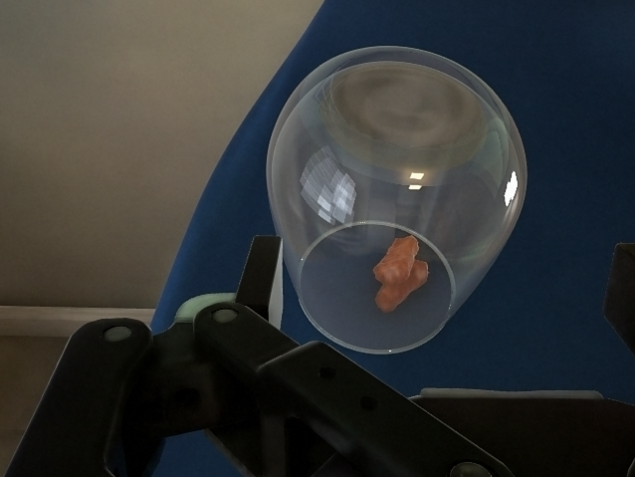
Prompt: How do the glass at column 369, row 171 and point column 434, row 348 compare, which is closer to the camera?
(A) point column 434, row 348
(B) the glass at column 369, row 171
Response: (B) the glass at column 369, row 171

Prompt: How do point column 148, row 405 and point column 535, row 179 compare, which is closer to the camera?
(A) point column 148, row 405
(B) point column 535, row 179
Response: (A) point column 148, row 405

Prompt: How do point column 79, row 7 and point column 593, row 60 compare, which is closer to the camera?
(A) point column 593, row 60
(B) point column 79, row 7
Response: (A) point column 593, row 60

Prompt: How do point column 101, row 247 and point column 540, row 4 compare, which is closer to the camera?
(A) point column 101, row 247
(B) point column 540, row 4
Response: (B) point column 540, row 4

